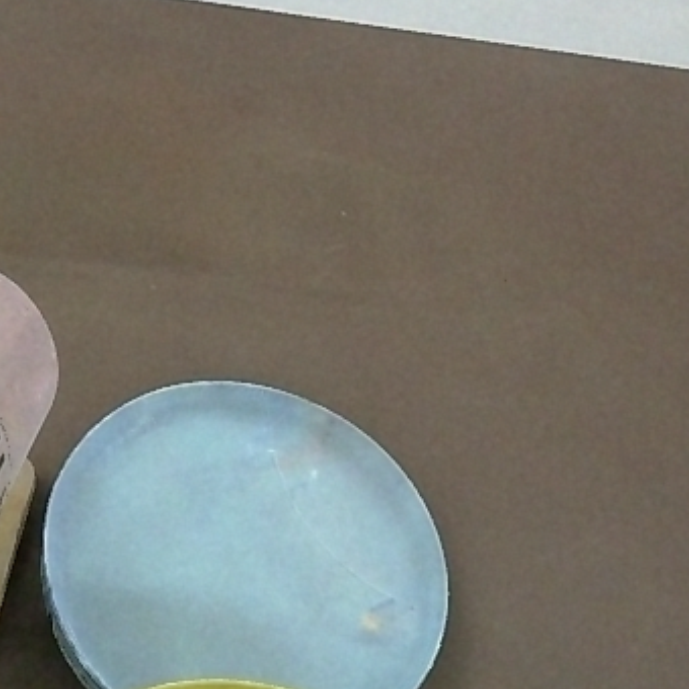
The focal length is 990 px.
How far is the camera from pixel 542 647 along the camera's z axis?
484 mm

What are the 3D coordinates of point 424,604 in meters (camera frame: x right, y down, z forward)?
(0.035, 0.119, 0.461)

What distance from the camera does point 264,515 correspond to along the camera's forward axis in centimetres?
47.1

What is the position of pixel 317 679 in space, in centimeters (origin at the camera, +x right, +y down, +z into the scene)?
(-1.3, 14.4, 42.6)

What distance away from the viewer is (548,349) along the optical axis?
24.08 inches

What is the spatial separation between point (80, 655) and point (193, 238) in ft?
0.934

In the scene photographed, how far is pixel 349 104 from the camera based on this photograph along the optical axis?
71.9cm

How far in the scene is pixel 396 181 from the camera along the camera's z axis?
2.221 feet

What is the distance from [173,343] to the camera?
0.541 m

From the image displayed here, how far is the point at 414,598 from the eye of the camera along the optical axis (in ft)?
1.526

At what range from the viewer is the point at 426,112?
2.410 ft

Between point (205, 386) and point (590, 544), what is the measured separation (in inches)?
8.44

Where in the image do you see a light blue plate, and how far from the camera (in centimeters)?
[292,548], 46.4 centimeters
